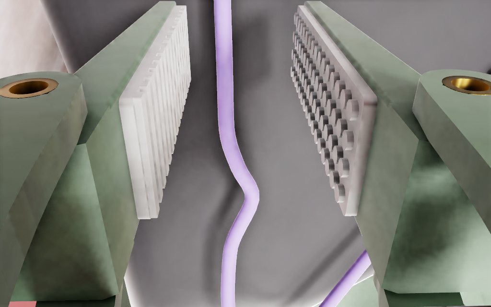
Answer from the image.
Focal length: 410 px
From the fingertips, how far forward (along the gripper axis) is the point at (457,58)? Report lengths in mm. 39 mm.
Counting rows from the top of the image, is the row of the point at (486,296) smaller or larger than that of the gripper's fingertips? Larger.
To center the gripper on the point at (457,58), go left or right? Right.
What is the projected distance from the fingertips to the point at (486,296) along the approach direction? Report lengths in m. 0.15 m.
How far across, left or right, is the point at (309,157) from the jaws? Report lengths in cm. Right: 3 cm.
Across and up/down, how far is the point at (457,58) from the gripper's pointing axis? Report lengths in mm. Right: 87 mm and down: 17 mm.
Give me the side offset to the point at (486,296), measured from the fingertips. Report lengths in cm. Right: 24 cm.
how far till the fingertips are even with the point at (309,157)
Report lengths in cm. 2 cm.
